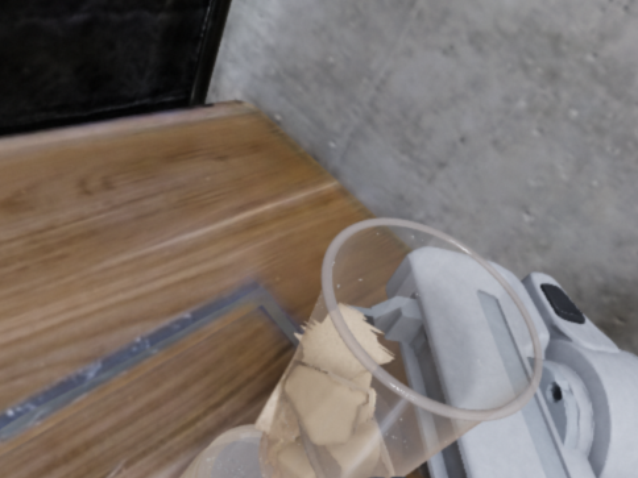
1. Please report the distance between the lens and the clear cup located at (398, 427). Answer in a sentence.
It's 197 mm away.
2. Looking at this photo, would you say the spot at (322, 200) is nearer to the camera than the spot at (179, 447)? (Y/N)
N.
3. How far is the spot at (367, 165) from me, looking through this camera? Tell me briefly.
Roughly 719 mm.
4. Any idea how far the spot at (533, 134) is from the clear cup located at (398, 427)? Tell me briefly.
Roughly 460 mm in a straight line.
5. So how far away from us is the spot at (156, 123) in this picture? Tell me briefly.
Approximately 691 mm.
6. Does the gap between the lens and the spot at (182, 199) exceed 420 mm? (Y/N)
Y.
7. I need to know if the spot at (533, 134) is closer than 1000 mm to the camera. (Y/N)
Y.
